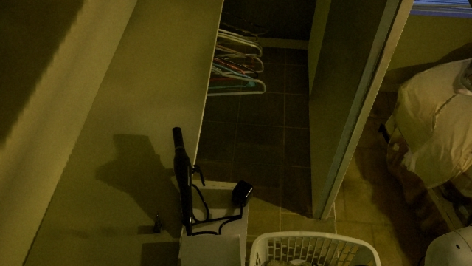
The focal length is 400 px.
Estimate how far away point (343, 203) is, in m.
2.741
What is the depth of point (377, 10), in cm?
127.0
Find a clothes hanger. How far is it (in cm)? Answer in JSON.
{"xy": [249, 83], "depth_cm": 145.6}
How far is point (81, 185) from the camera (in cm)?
86.8
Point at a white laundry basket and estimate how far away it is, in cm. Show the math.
Position in the image: (363, 253)
Opposite edges: (251, 248), (374, 248)
Apparent size = 374 − 251 = 123 px
Actual size ≈ 56.6 cm
Depth = focal length × actual size / apparent size = 400 × 56.6 / 123 = 184.1 cm
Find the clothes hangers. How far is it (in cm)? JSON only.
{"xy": [212, 69], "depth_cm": 133.8}
